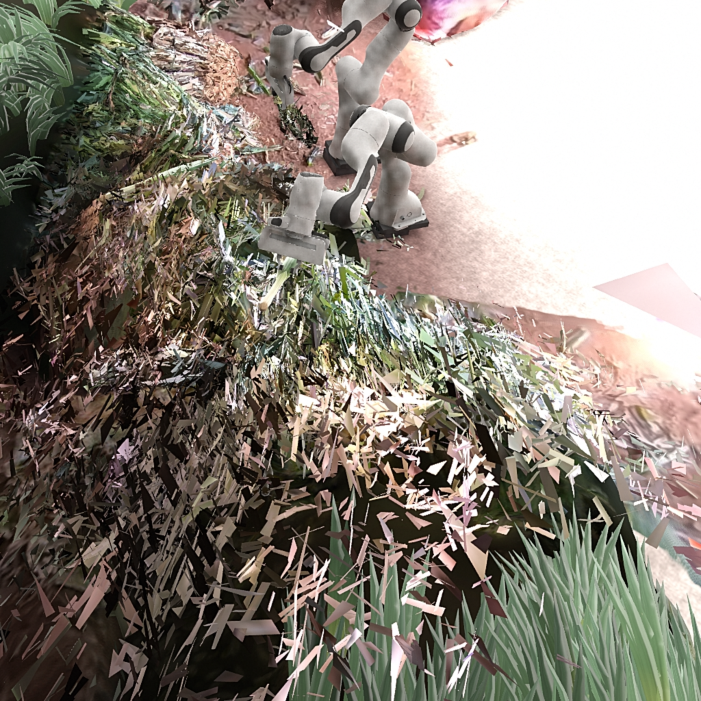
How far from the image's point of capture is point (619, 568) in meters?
1.813

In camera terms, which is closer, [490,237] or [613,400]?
[613,400]

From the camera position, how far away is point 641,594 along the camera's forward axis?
65.14 inches

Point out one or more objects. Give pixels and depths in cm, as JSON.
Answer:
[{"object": "leek", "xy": [278, 281], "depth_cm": 235.7}]

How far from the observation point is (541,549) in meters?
1.706

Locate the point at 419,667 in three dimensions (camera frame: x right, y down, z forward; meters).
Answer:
(0.113, 0.514, 1.346)

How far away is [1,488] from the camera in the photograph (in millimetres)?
2304

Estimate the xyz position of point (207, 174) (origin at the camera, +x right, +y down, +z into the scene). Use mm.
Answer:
(-461, -565, 2672)

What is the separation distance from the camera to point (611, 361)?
303.4 cm

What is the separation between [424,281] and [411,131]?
650 millimetres

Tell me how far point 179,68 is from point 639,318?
2.087m

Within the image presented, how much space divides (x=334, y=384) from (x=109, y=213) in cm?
107.5

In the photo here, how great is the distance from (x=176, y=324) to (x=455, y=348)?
0.857 m

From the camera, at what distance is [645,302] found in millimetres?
2821

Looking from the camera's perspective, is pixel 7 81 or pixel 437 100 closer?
pixel 7 81

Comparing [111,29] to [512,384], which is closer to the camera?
[512,384]

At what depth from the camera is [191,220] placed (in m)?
2.564

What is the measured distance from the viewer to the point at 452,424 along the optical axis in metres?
2.097
